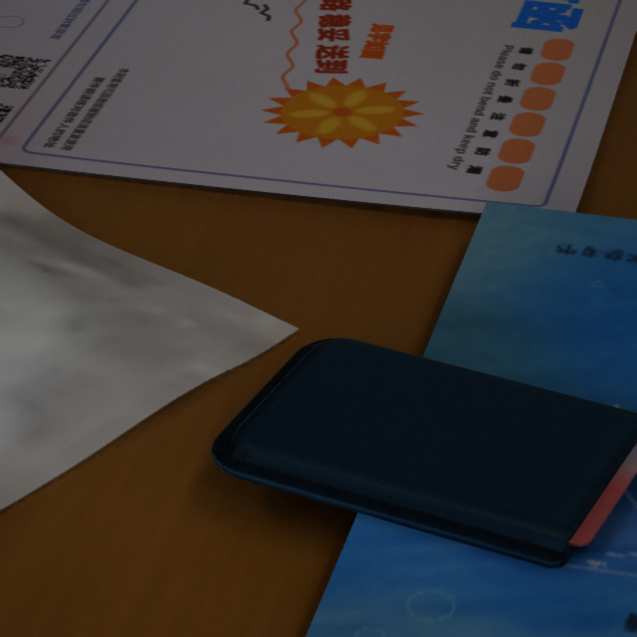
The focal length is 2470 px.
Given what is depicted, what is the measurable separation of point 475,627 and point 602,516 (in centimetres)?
4.6

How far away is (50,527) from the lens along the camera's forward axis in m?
0.571

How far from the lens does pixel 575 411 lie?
0.575 metres

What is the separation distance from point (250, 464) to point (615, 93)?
0.250 m

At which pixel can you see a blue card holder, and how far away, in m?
(438, 458), 0.558 m

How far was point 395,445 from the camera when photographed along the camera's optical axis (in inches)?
22.16

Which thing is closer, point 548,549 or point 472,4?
point 548,549

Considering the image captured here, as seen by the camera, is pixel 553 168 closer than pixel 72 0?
Yes

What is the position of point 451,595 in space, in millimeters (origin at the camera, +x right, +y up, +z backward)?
(28, -59, -524)

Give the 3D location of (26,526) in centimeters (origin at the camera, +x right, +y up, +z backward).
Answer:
(-6.7, -4.8, -57.1)

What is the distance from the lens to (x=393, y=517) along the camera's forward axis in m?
0.546

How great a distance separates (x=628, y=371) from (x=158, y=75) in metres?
0.231

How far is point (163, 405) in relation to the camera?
23.97 inches

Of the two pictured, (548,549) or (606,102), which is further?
(606,102)

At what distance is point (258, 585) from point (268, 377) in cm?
8.7

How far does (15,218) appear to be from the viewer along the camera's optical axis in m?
0.683

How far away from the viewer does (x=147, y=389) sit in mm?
615

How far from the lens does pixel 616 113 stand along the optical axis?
2.481 feet
